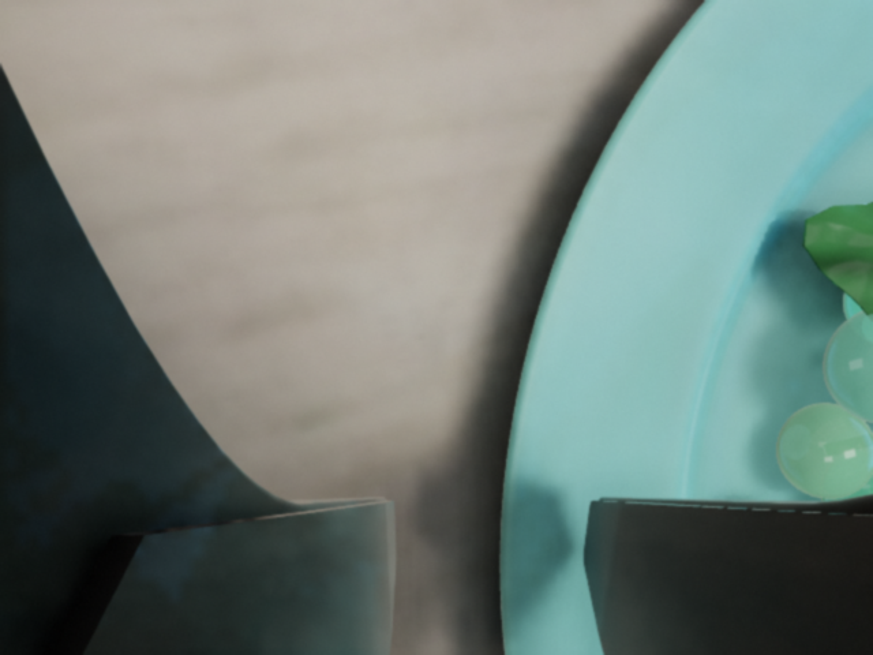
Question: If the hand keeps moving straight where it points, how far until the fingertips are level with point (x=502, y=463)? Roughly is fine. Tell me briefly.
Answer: Along the gripper's pointing direction, point (x=502, y=463) lies ahead of the fingertips by 2 centimeters.

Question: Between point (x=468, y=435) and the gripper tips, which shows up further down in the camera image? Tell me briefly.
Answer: The gripper tips are further down in the camera image.

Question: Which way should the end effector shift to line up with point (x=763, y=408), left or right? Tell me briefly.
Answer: With the gripper as reference, point (x=763, y=408) sits to the right.

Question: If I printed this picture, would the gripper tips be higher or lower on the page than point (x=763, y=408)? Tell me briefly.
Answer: The gripper tips are lower in the picture.

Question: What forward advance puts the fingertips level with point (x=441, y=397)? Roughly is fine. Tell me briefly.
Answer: Measured along the approach axis, the fingertips are short of point (x=441, y=397) by 2 centimeters.

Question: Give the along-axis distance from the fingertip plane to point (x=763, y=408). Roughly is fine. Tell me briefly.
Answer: Point (x=763, y=408) lies ahead of the gripper tips, along the gripper axis, by 3 centimeters.

